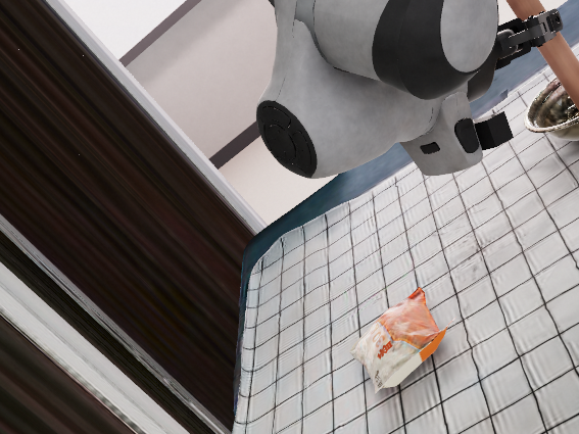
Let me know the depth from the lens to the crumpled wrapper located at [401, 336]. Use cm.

approx. 77cm

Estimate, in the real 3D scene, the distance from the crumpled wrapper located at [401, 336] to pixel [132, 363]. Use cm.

approx. 58cm

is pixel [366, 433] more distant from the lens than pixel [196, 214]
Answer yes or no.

no

